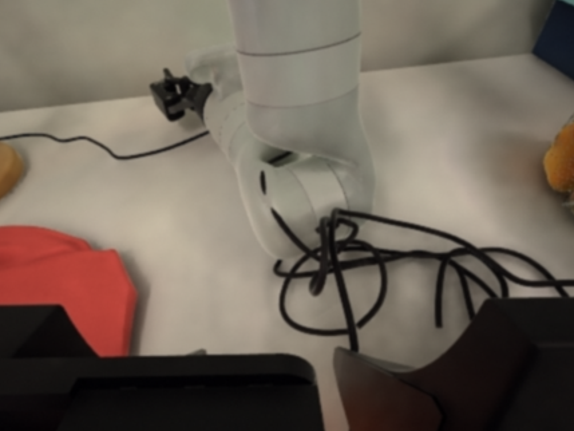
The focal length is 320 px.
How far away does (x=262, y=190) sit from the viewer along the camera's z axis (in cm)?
22.6

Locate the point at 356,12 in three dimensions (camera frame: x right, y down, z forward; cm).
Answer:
(3.5, -10.2, 16.7)

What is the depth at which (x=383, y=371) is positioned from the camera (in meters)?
0.097

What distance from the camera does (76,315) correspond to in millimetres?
223

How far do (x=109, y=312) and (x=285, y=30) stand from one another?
0.698 ft

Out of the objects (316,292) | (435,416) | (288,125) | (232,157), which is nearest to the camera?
(435,416)

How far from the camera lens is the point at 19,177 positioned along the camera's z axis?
36.6 cm

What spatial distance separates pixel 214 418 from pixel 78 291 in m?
0.252

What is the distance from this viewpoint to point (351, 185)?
9.19 inches

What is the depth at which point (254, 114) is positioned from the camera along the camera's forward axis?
193mm

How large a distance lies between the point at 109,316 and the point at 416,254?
0.736ft

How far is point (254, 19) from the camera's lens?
0.158m

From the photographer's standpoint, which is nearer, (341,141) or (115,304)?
(341,141)

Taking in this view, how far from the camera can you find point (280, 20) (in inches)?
6.06

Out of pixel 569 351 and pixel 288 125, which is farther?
pixel 288 125

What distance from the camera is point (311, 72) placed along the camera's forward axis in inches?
6.60

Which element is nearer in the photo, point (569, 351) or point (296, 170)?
point (569, 351)

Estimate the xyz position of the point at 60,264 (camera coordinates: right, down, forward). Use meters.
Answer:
(-0.183, 0.039, 0.254)

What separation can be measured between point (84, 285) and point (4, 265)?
8.1cm

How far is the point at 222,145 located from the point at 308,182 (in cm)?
12.7

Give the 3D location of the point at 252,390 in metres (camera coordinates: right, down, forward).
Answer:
(-0.004, 0.021, 0.039)

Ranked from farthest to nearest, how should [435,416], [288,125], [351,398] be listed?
1. [288,125]
2. [351,398]
3. [435,416]

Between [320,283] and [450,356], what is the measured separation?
0.093 meters
